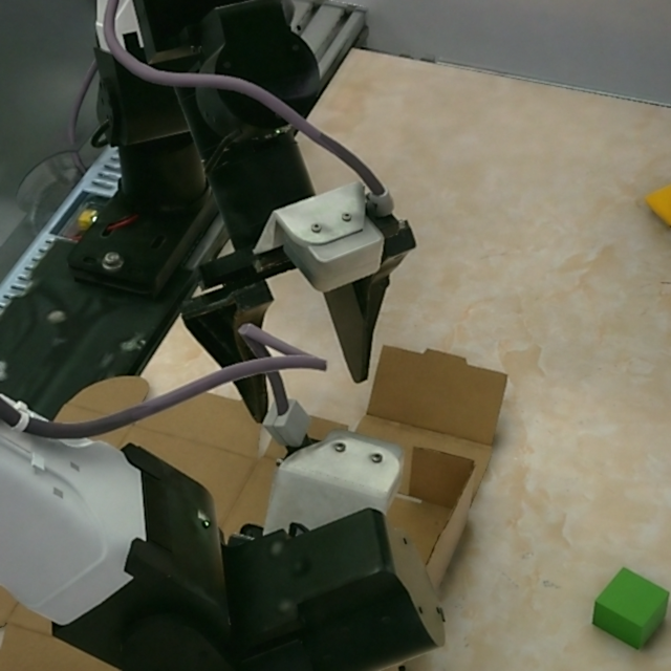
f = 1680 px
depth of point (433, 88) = 1385 mm
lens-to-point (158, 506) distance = 695 mm
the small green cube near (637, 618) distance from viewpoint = 959 mm
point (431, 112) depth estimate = 1361 mm
